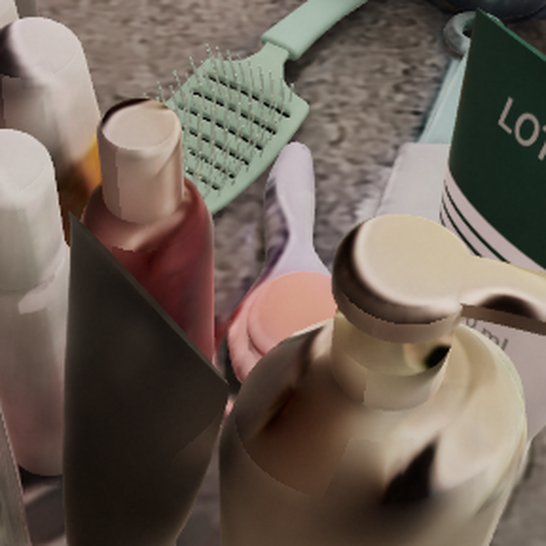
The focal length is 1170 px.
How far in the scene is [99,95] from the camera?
2.038 feet

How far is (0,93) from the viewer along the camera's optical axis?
1.380 ft

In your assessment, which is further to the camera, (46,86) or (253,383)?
(46,86)

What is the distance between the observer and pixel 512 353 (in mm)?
404

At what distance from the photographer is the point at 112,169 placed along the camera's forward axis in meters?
0.405

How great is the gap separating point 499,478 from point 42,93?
20.7 centimetres

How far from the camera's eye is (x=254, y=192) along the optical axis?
0.580 metres

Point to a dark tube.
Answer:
[126, 382]

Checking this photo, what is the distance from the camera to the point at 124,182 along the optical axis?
408mm

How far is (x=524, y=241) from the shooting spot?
37.8cm

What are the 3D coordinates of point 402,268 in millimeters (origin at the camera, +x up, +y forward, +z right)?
(1, 295, 32)

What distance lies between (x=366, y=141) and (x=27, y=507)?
25.7 cm

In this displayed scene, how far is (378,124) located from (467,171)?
22.7cm

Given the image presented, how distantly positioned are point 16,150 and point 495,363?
0.158m

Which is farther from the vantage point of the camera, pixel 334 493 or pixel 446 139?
pixel 446 139

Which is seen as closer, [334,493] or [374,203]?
[334,493]

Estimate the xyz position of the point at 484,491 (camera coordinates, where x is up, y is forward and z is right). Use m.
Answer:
(-0.062, 0.343, 0.060)

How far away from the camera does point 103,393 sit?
14.21 inches
